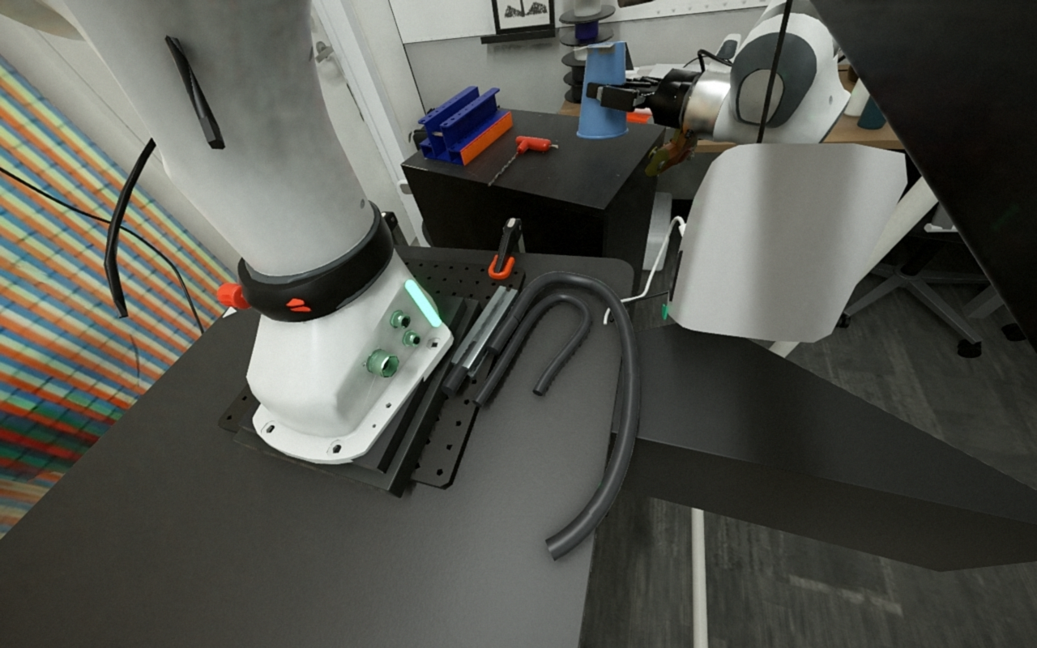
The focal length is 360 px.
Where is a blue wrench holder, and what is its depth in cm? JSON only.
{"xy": [459, 119], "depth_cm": 73.3}
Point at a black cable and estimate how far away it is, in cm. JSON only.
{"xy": [624, 435], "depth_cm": 34.4}
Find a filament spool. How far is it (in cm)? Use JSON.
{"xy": [578, 14], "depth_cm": 129.2}
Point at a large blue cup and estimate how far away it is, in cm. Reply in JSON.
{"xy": [610, 122], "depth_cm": 62.1}
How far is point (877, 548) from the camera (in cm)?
41.5
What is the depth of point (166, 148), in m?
0.201
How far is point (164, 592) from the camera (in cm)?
33.3
